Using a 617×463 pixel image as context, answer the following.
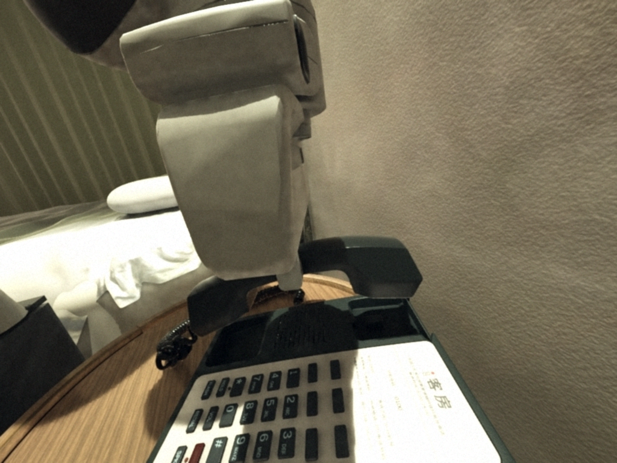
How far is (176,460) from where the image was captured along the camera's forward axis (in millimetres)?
139

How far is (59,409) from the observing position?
0.219 m

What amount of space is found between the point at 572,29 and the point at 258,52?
0.637 ft

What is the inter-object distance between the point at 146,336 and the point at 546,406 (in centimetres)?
43.6

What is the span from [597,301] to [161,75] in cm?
27.9

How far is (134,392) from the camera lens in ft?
0.736

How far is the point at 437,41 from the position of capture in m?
0.211

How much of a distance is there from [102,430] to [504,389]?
381mm

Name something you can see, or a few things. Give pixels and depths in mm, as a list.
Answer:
- black phone handset (368,257): 175 mm
- pillow (152,196): 908 mm
- black coiled phone cord (176,346): 204 mm

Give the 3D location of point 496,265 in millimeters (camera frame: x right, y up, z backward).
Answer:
(175, -32, -210)

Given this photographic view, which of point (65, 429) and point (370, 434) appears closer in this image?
point (370, 434)

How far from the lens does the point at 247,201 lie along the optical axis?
3.18 inches

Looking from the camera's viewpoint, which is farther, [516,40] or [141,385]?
[141,385]

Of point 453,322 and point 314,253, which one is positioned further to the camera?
point 453,322

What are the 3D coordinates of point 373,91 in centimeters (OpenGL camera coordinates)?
(8.8, 18.9, -30.7)

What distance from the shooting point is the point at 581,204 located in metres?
0.149

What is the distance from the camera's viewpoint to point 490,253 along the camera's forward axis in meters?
0.213

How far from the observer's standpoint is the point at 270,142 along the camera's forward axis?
0.077m
